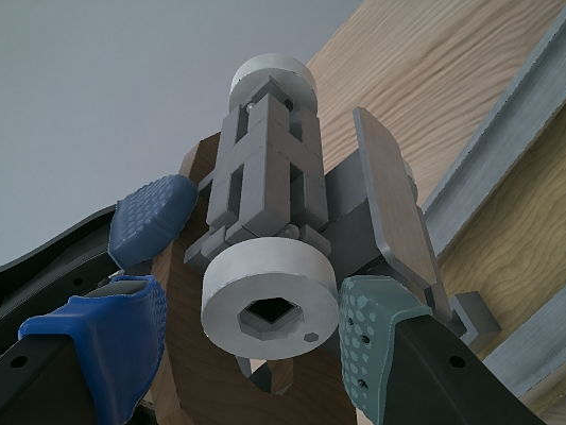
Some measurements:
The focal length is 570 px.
* **extra depth of the surface at (492,165) over the white wheel near (253,275):** 6.9 inches
* **extra depth of the surface at (4,49) over the surface at (310,160):** 33.0 inches
* **extra depth of the surface at (310,41) over the surface at (419,132):** 32.5 inches
* **the white wheel near (253,275) / the surface at (492,165) distance:** 8.4 inches
* **distance camera to the surface at (150,50):** 43.6 inches
* **depth to the surface at (56,108):** 43.7 inches
